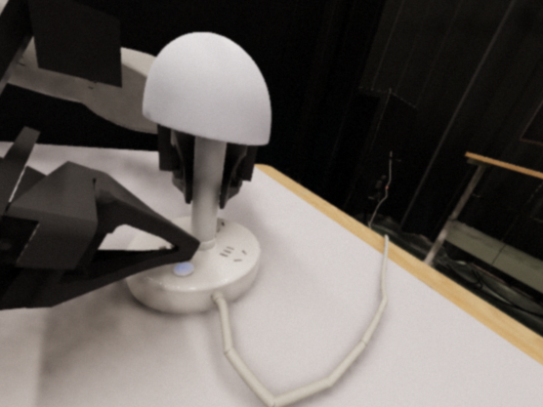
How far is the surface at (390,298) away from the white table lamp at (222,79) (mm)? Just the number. 269
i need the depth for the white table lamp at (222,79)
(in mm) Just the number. 140
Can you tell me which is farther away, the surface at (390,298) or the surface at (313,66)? surface at (313,66)
